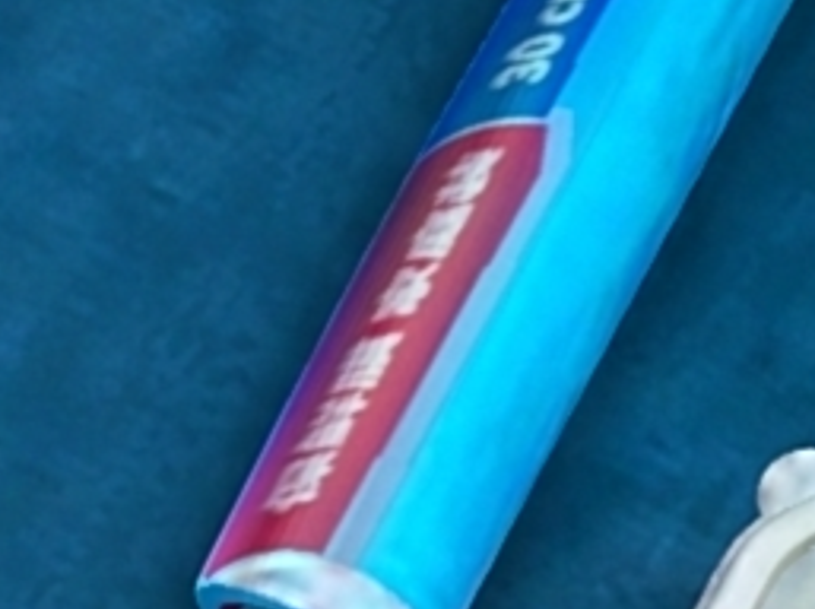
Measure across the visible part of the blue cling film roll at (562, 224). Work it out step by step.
True span ≈ 4.8 cm
Endpoints: (421, 149), (647, 269)
Span in the image = √((647 - 421)² + (269 - 149)²) = 256 px
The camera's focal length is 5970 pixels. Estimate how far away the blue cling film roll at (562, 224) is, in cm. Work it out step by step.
Depth = focal length × true span / span in the image = 5970 × 4.8 / 256 = 111.9 cm
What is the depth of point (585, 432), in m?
1.127
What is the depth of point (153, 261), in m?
1.127
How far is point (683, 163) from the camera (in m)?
1.110
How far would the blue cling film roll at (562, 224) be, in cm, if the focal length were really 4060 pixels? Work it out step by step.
Depth = focal length × true span / span in the image = 4060 × 4.8 / 256 = 76.1 cm
